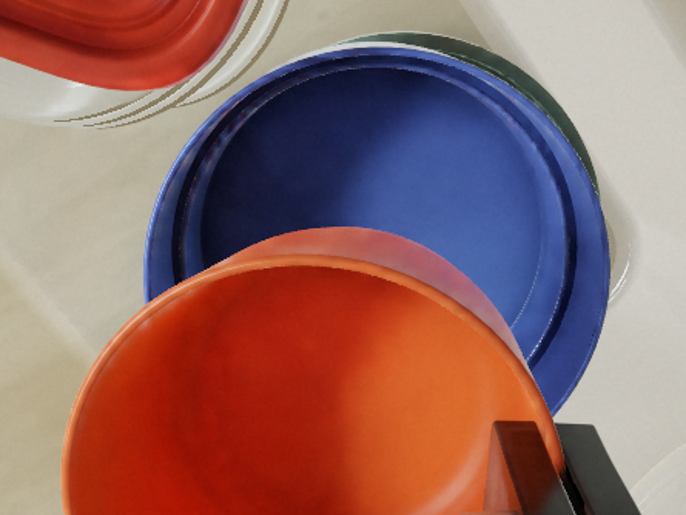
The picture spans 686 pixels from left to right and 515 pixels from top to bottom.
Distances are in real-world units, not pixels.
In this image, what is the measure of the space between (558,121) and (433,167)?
36 mm

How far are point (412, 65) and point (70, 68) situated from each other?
3.45 inches

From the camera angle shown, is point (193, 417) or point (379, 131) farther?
point (379, 131)

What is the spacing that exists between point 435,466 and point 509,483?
0.173 ft

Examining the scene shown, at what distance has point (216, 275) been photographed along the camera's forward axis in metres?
0.146

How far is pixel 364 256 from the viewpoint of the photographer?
14.8 cm

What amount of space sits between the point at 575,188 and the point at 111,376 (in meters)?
0.132

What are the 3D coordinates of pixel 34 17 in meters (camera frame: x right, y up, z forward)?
(-0.056, 0.043, 0.196)

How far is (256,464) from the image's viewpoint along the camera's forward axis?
0.658ft

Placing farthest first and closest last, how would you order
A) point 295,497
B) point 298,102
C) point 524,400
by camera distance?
point 298,102
point 295,497
point 524,400

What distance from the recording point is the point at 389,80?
0.895 ft

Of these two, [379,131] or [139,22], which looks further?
[379,131]

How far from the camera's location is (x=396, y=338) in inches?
7.54

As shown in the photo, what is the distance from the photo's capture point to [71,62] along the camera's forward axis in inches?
7.67

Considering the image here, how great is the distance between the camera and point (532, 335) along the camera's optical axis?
275mm

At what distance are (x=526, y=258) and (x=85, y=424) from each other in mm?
157

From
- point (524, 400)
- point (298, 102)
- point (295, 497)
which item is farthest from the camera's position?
point (298, 102)

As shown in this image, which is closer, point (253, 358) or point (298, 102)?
point (253, 358)

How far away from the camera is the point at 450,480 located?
196mm

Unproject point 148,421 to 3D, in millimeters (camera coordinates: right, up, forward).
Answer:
(-34, -29, 186)

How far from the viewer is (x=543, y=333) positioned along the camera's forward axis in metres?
0.269

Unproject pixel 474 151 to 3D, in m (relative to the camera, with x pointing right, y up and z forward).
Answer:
(0.035, 0.028, 0.278)

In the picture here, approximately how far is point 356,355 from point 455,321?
0.76 inches
